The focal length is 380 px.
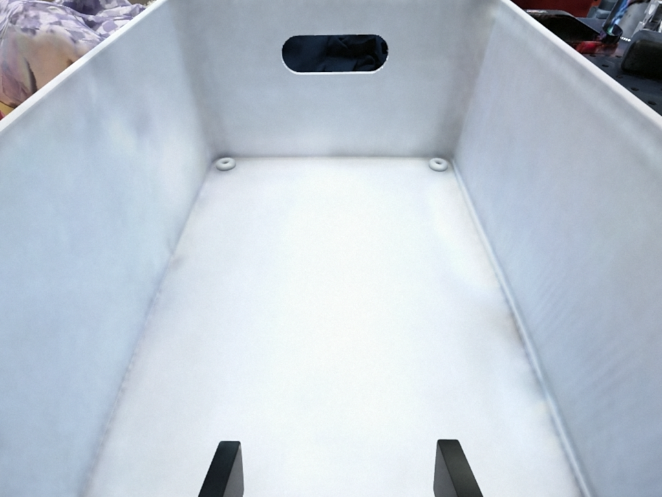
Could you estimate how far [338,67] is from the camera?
56.8cm

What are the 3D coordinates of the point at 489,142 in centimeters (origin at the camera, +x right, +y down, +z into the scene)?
(13.7, -9.2, 33.2)

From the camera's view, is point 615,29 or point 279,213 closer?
point 279,213

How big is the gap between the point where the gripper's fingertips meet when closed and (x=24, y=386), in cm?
14.1

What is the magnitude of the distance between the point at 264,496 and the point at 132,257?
0.170 m

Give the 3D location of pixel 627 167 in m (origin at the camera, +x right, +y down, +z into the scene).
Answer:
(0.141, -0.039, 0.182)

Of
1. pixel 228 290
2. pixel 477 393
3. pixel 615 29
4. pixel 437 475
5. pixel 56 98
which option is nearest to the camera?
pixel 437 475

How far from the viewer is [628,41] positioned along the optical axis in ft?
1.438

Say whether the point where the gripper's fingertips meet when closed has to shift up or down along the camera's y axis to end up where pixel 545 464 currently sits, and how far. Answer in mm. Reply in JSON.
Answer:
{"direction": "down", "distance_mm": 49}

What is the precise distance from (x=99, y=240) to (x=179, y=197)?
121 millimetres

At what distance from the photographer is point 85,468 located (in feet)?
0.674

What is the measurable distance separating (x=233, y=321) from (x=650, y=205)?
24.4 cm

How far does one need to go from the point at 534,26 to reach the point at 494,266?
0.577 ft

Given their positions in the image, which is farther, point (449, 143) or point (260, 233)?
point (449, 143)

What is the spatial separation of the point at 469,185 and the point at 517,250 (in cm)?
11.0

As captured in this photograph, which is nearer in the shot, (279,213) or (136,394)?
(136,394)

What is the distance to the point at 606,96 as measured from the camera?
0.197 metres

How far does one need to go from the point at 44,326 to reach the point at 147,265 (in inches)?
4.08

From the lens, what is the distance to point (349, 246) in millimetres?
322

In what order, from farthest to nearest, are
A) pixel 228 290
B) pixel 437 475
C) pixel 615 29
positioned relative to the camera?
pixel 615 29 > pixel 228 290 > pixel 437 475

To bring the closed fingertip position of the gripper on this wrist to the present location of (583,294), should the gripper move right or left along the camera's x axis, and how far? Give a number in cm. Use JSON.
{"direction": "right", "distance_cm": 13.6}

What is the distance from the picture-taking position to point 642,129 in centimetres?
17.4

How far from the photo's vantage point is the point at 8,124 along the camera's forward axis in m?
0.164

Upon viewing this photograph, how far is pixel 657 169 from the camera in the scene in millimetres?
166

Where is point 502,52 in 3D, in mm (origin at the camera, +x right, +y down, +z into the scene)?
(140, -159, 312)

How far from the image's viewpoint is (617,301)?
0.186 metres

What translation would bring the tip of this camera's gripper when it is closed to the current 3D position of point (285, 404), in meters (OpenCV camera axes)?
(-0.030, 0.021, 0.094)
